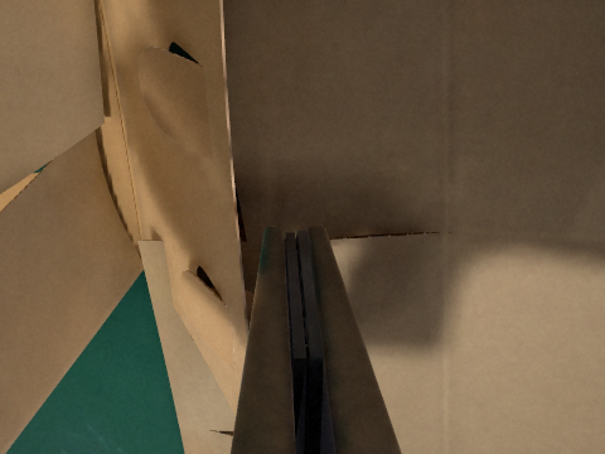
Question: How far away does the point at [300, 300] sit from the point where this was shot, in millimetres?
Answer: The distance from the camera to the point at [300, 300] comes out to 122 mm.

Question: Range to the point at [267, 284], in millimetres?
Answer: The distance from the camera to the point at [267, 284] comes out to 125 mm.

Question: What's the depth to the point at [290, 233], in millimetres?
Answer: Looking through the camera, the point at [290, 233] is about 149 mm away.

